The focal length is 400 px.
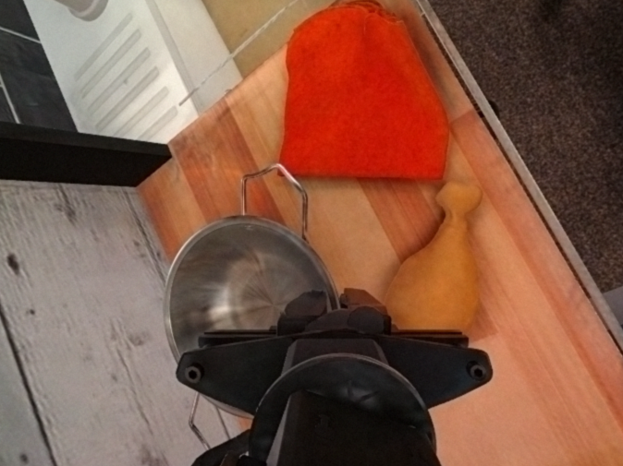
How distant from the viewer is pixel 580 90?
627mm

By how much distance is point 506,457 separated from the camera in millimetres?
217

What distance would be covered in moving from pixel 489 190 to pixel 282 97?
145 millimetres

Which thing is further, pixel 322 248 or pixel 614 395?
pixel 322 248

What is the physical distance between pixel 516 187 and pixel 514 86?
1.862 feet

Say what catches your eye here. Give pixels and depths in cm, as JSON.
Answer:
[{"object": "orange cloth", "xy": [343, 98], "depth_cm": 23.9}, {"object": "chicken leg", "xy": [436, 275], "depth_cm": 20.2}]

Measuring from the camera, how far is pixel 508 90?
26.50 inches

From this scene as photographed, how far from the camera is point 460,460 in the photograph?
0.228 meters

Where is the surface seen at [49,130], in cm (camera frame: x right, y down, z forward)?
(-15.5, -6.1, 23.9)

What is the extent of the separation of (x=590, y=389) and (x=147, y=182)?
0.327m

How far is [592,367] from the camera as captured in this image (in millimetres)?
197

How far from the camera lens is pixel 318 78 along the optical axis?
246mm

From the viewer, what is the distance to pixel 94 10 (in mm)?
333

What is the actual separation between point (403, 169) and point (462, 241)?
54mm

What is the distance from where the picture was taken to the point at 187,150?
12.04 inches

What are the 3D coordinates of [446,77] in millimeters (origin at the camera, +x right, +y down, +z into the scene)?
(76, -87, 220)

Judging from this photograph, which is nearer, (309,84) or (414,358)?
(414,358)

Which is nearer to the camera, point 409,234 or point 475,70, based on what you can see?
point 409,234
